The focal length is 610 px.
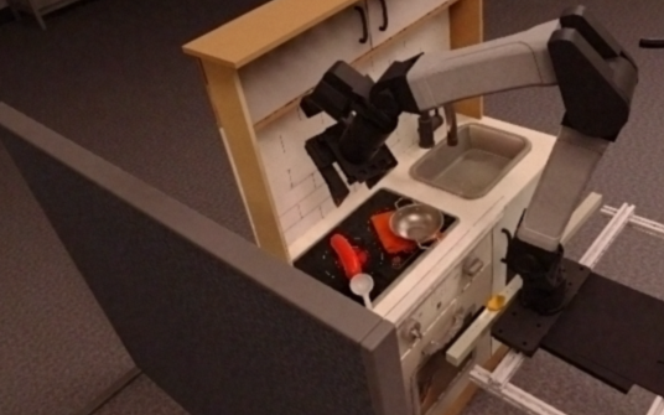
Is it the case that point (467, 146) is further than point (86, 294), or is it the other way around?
point (86, 294)

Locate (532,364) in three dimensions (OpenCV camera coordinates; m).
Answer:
(0.534, 0.420, 1.589)

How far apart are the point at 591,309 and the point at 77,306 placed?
5.589 ft

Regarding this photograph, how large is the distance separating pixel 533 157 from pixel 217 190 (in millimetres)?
1501

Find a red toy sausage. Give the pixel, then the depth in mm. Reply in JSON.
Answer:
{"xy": [351, 264], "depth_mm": 1032}

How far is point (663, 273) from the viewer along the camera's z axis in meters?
1.753

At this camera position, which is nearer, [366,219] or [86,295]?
[366,219]

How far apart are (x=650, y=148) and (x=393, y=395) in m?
1.925

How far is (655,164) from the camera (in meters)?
2.141

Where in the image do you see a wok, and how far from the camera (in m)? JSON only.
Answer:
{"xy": [431, 219], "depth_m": 1.108}

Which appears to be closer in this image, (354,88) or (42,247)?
(354,88)

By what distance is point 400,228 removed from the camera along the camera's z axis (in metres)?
1.110

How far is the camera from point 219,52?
80.6 cm

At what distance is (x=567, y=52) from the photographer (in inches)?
24.38

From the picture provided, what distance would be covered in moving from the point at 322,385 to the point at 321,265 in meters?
0.309

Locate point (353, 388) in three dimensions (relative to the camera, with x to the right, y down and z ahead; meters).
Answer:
(0.027, 0.220, 0.734)

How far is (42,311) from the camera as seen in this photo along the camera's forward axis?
2067 millimetres

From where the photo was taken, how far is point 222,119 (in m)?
0.921

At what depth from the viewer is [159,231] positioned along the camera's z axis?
0.909 m
